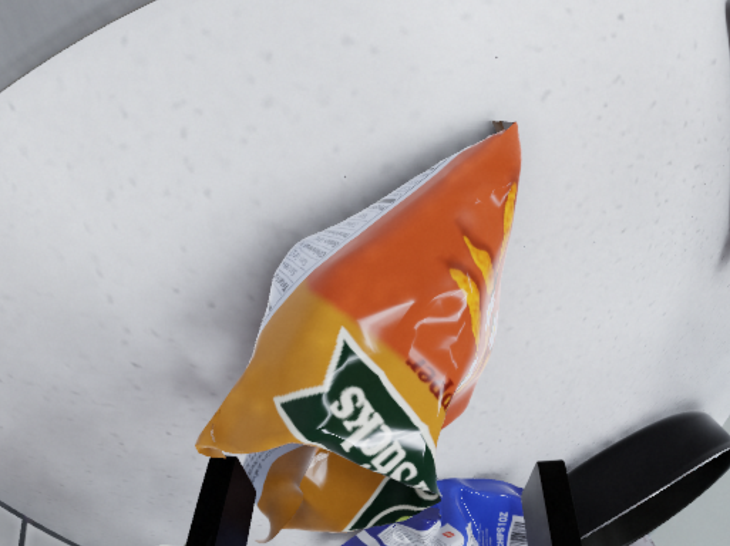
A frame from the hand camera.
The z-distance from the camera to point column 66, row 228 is 116 millimeters.
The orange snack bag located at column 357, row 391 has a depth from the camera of 85 millimeters.
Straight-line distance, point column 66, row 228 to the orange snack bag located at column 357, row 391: 101 millimeters.
